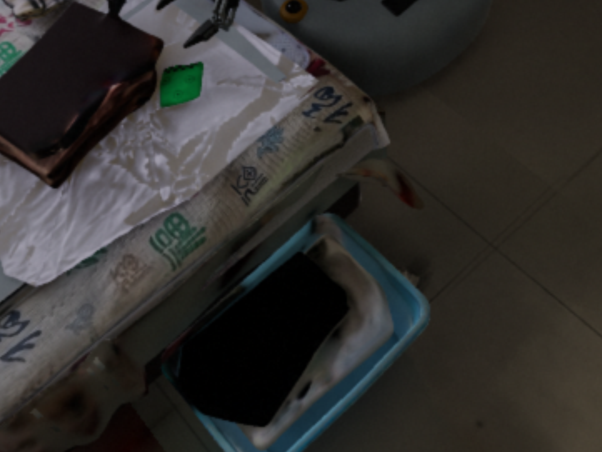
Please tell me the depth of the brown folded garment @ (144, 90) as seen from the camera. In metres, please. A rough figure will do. That's 1.3 m.
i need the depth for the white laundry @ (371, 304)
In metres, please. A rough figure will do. 1.3 m from the camera.
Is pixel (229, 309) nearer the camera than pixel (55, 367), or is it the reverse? Pixel (55, 367) sits closer.
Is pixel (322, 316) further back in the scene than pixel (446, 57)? no
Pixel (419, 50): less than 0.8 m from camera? no
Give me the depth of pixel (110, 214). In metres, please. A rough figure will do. Its depth is about 1.2 m.
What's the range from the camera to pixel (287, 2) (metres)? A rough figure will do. 1.6 m, roughly.
